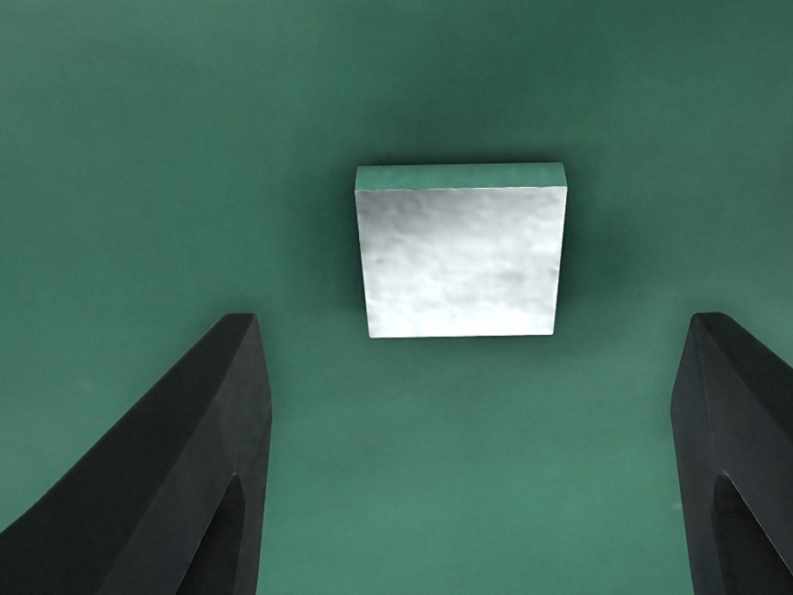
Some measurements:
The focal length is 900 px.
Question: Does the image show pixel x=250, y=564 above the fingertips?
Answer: No.

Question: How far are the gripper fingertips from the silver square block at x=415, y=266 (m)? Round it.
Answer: About 0.01 metres from the silver square block at x=415, y=266.

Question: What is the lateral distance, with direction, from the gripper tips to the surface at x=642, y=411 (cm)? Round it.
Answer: Looks like 2 centimetres to the right.

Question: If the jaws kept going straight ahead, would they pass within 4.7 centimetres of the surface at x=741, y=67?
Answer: Yes.

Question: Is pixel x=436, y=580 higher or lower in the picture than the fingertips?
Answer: In the picture, pixel x=436, y=580 appears lower than the fingertips.

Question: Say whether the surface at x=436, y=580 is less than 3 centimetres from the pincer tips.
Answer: No.

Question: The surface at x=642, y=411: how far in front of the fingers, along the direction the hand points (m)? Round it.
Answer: Looks like 0.01 metres.

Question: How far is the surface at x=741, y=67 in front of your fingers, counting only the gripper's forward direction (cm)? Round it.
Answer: Close to 1 centimetre.

